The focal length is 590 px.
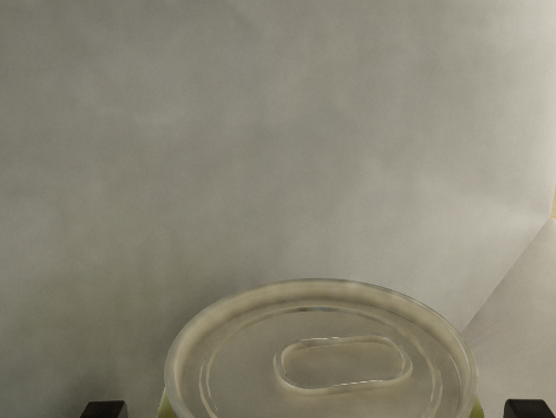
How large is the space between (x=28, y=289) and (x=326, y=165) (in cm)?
10.1

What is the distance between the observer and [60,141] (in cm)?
10.8

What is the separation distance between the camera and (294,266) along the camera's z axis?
0.183m

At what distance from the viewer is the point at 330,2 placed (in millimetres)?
168

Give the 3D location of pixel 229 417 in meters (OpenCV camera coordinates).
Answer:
(-0.007, 0.032, 0.093)

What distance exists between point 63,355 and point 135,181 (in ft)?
0.122

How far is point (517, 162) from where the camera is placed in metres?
0.383

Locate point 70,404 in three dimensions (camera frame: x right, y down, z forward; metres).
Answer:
(-0.042, 0.040, 0.123)

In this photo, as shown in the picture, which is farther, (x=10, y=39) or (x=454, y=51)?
(x=454, y=51)

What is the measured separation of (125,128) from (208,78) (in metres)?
0.025

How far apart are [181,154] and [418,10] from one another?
0.410 feet

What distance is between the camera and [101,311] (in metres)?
0.124

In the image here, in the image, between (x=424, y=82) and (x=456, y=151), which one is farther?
(x=456, y=151)

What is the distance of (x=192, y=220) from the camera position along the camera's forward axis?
0.141 metres

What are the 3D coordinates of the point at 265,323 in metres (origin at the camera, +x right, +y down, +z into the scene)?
(-0.002, 0.022, 0.117)

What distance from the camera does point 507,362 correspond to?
331 mm

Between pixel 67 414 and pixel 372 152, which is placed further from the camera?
pixel 372 152

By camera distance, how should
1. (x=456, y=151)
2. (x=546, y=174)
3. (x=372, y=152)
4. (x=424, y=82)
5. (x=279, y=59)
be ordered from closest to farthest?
1. (x=279, y=59)
2. (x=372, y=152)
3. (x=424, y=82)
4. (x=456, y=151)
5. (x=546, y=174)

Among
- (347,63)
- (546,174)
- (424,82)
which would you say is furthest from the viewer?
(546,174)

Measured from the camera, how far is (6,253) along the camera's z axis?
4.09 inches

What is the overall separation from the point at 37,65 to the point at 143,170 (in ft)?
0.103

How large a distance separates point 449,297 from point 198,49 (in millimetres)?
236

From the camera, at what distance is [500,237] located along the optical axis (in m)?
0.386
